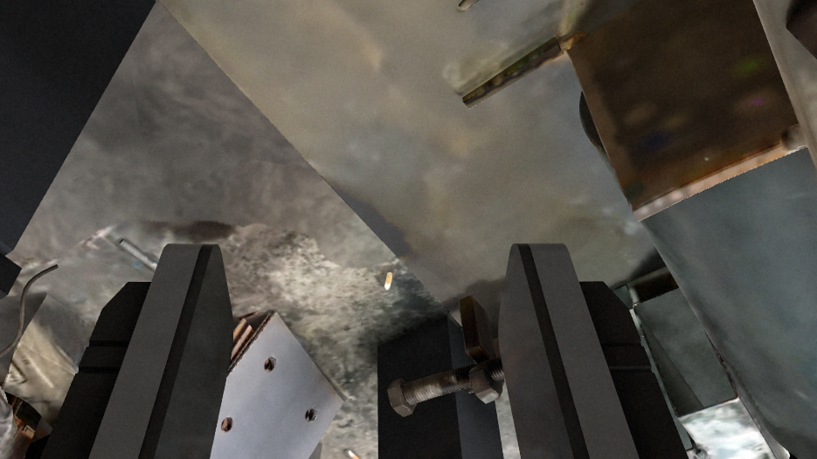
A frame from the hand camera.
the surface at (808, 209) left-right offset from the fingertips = 18 cm right
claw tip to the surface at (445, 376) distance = 41 cm
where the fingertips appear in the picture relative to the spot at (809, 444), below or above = above
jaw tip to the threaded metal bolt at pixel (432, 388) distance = 42 cm
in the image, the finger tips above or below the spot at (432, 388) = above
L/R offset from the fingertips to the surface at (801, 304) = 20 cm right
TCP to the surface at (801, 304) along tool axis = 16 cm
